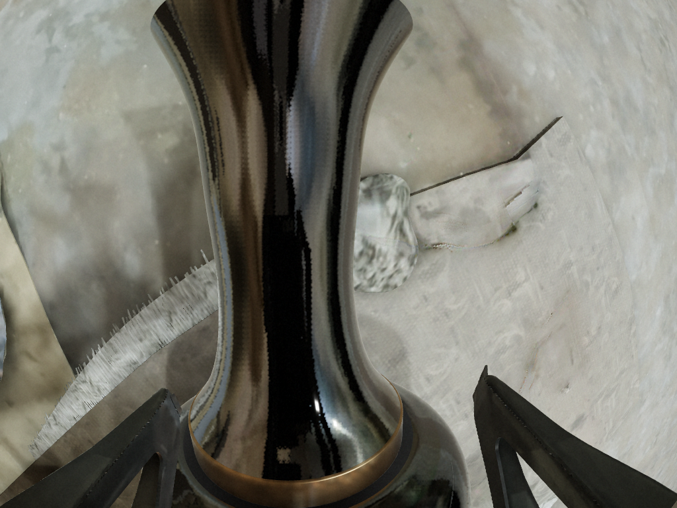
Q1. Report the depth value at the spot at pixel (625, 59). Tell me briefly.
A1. Roughly 13.5 in from the viewpoint.

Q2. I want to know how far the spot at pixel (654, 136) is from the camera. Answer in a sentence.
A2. I'd say 14.5 in.

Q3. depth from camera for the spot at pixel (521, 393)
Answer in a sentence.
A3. It's about 14.4 in away.

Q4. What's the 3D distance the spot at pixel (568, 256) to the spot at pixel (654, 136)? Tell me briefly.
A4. approx 11.6 in

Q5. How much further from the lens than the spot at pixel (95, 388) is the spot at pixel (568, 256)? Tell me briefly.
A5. Something like 2.5 in.

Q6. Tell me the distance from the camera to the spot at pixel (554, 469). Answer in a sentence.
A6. The depth is 2.2 in.

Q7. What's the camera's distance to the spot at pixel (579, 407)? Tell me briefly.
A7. Somewhere near 15.6 in.

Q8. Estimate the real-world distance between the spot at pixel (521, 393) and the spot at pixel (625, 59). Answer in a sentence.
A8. I get 20.0 in.

